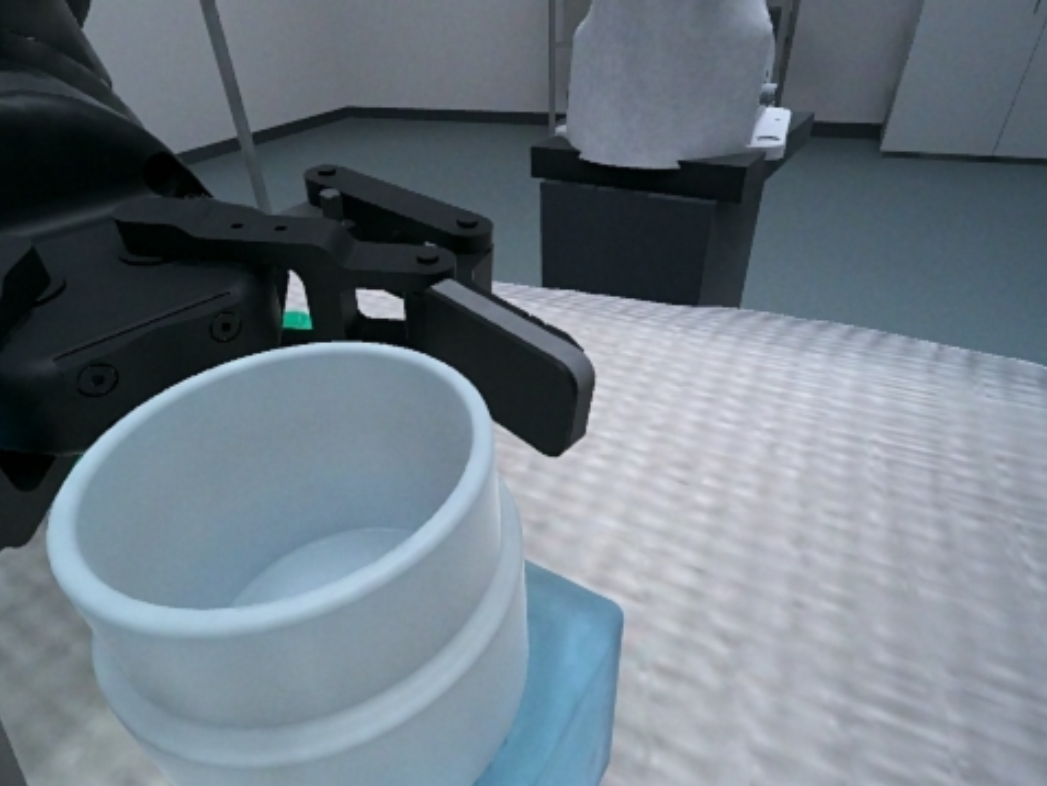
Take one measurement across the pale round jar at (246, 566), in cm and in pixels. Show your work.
True size ≈ 4.5 cm
Opposite edges: (51, 566), (524, 566)
Apparent size = 524 - 51 = 473 px
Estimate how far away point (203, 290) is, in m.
0.11
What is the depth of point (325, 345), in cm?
8.1
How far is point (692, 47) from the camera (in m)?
0.39
